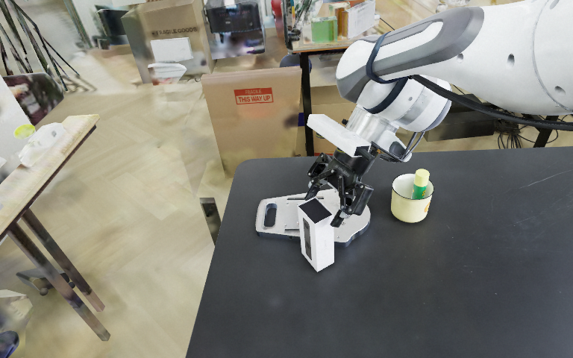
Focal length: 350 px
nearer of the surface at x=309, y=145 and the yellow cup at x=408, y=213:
The yellow cup at x=408, y=213.
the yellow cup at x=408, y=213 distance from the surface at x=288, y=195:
0.3 m.
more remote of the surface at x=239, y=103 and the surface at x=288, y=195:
The surface at x=239, y=103.
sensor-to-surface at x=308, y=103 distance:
1.9 m.
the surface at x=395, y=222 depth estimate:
0.9 m.
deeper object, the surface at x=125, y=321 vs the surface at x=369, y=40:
The surface at x=125, y=321.
